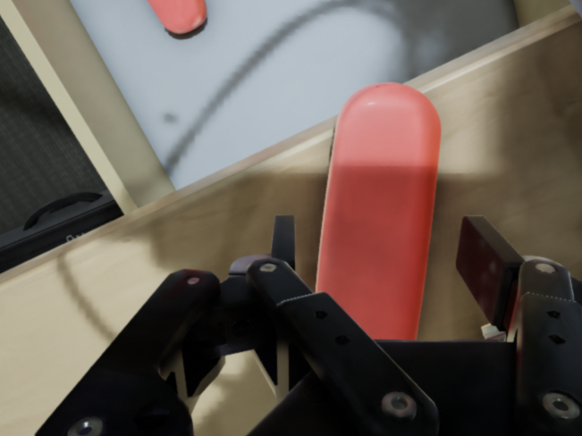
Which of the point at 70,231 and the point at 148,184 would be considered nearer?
the point at 148,184

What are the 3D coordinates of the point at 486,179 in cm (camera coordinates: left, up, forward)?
(-7.9, 1.6, 18.4)

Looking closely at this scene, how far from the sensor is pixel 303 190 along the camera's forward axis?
18.8 cm

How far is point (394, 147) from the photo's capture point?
161 mm

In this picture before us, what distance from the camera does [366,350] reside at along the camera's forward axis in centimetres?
8.2

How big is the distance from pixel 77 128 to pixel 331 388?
0.293 meters

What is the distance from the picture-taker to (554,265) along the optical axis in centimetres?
12.0

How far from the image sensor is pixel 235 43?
0.366 meters

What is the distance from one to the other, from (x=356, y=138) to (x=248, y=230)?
0.063m

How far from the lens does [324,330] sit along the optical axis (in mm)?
88

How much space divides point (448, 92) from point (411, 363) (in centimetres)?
11.7

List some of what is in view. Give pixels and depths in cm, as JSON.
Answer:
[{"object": "red elongated case", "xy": [379, 244], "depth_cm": 17.5}]

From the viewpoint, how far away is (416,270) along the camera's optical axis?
179mm

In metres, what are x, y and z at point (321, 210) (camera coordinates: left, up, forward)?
(-0.013, 0.003, 0.191)

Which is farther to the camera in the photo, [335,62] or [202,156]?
[202,156]

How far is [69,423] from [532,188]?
18.0 centimetres

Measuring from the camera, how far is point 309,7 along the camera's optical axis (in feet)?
1.162

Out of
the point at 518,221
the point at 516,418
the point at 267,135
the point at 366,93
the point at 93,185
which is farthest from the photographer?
the point at 93,185
